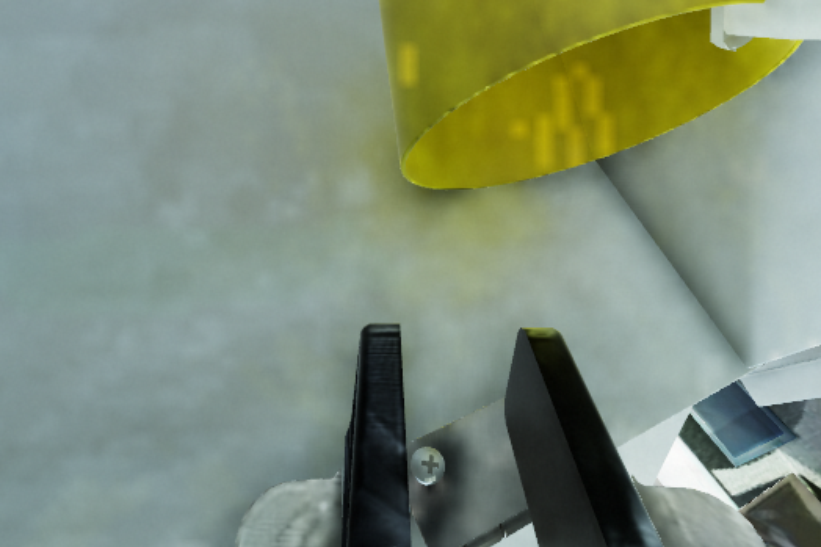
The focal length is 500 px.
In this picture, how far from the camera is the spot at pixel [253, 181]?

127 millimetres

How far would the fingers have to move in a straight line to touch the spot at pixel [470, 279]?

41 millimetres

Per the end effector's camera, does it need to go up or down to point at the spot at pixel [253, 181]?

up

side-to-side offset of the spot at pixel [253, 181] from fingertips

46 millimetres to the left

